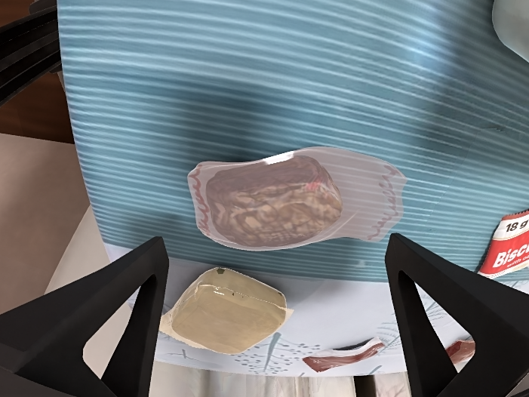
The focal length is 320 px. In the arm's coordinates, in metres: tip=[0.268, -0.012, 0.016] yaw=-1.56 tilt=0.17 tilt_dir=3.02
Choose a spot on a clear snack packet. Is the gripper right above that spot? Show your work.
Clear snack packet: at (264, 192)
Where the gripper would land: (277, 210)
Error right in the picture ≈ -0.005 m
Error up in the picture ≈ 0.011 m
Picture right, in the arm's axes = (cos(yaw), sin(yaw)) = (cos(-1.56), sin(-1.56)) = (0.011, -1.000)
Picture up, in the arm's axes = (-sin(yaw), cos(yaw)) = (1.000, 0.011)
Move = error right × picture right + error up × picture up = -0.005 × (0.011, -1.000) + 0.011 × (1.000, 0.011) = (0.011, 0.005) m
Target = tip + move = (0.268, -0.012) + (0.011, 0.005) = (0.279, -0.007) m
Distance to move = √(0.011² + 0.005²) = 0.012 m
Lined up (within 0.02 m)? 0.012 < 0.02, so yes
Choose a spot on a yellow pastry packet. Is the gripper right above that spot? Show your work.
Yellow pastry packet: at (216, 326)
Where the gripper would land: (277, 210)
Error right in the picture ≈ -0.038 m
Error up in the picture ≈ -0.090 m
Picture right, in the arm's axes = (cos(yaw), sin(yaw)) = (cos(-1.56), sin(-1.56)) = (0.011, -1.000)
Picture up, in the arm's axes = (-sin(yaw), cos(yaw)) = (1.000, 0.011)
Move = error right × picture right + error up × picture up = -0.038 × (0.011, -1.000) + (-0.090) × (1.000, 0.011) = (-0.090, 0.037) m
Target = tip + move = (0.268, -0.012) + (-0.090, 0.037) = (0.178, 0.025) m
Distance to move = √((-0.090)² + 0.037²) = 0.097 m
Lined up (within 0.02 m)? 0.097 ≥ 0.02, so no
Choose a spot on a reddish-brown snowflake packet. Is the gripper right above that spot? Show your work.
Reddish-brown snowflake packet: at (330, 358)
Where the gripper would land: (277, 210)
Error right in the picture ≈ 0.051 m
Error up in the picture ≈ -0.221 m
Picture right, in the arm's axes = (cos(yaw), sin(yaw)) = (cos(-1.56), sin(-1.56)) = (0.011, -1.000)
Picture up, in the arm's axes = (-sin(yaw), cos(yaw)) = (1.000, 0.011)
Move = error right × picture right + error up × picture up = 0.051 × (0.011, -1.000) + (-0.221) × (1.000, 0.011) = (-0.220, -0.053) m
Target = tip + move = (0.268, -0.012) + (-0.220, -0.053) = (0.048, -0.065) m
Distance to move = √((-0.220)² + (-0.053)²) = 0.226 m
Lined up (within 0.02 m)? 0.226 ≥ 0.02, so no
